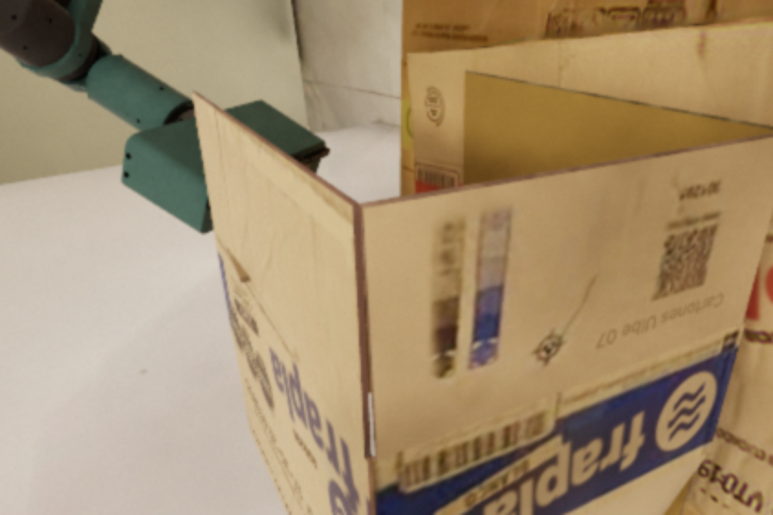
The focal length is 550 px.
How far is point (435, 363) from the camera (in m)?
0.18
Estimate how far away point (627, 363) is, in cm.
22.8
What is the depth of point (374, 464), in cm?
18.4
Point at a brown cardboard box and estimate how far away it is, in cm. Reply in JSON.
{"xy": [557, 435], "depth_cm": 22.5}
